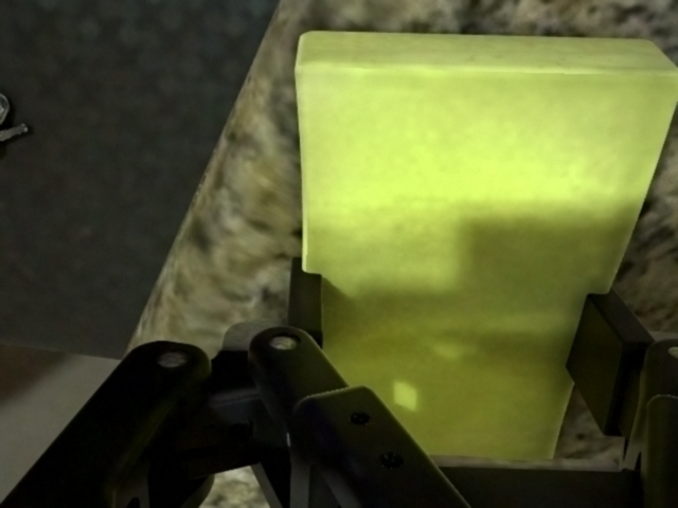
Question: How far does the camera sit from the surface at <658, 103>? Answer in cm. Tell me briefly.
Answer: I'd estimate 13 centimetres.

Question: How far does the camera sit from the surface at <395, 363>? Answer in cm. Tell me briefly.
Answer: I'd estimate 17 centimetres.

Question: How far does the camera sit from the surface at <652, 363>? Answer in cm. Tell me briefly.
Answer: I'd estimate 12 centimetres.

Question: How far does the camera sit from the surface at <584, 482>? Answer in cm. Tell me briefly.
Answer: I'd estimate 10 centimetres.

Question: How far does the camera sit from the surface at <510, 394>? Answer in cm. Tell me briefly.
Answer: I'd estimate 17 centimetres.

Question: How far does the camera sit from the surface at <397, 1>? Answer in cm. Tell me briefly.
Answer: I'd estimate 14 centimetres.

